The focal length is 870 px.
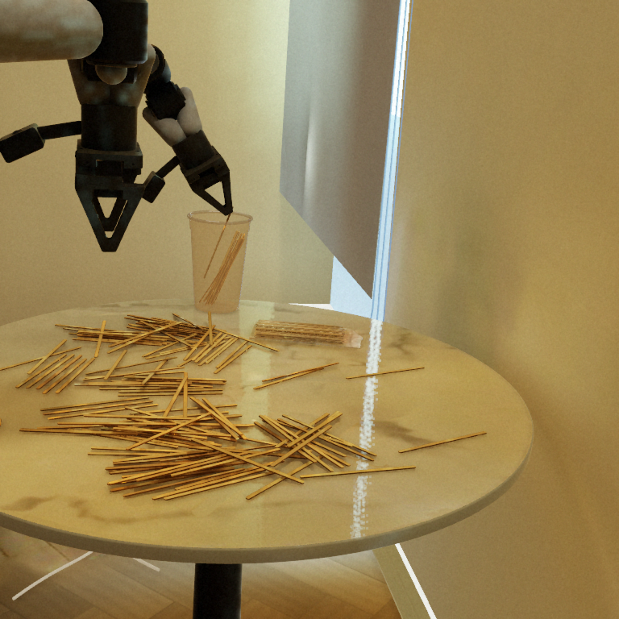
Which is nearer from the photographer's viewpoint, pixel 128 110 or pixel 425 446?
pixel 128 110

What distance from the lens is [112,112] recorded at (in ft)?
2.861

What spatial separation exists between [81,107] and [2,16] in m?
0.213

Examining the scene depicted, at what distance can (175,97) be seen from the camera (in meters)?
1.354

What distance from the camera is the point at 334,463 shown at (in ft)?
3.093

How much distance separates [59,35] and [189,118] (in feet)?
2.107

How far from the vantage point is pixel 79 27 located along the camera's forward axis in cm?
73.4

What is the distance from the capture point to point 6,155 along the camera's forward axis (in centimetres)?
86.8

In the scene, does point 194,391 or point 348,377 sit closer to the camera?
point 194,391

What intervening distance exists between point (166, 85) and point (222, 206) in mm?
210

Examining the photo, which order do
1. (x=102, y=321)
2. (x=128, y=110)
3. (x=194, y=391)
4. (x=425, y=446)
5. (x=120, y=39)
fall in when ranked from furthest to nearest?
(x=102, y=321), (x=194, y=391), (x=425, y=446), (x=128, y=110), (x=120, y=39)

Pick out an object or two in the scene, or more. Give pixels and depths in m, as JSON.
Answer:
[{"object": "translucent cup", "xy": [218, 238], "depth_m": 1.406}]

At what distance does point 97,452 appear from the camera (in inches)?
36.76

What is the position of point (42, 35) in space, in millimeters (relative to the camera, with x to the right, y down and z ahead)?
(-218, -223, 708)

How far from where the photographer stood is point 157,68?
1334 millimetres

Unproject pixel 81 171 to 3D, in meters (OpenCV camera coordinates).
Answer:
(-0.225, -0.136, 0.853)

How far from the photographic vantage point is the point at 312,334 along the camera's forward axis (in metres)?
1.343

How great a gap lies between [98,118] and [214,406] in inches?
15.10
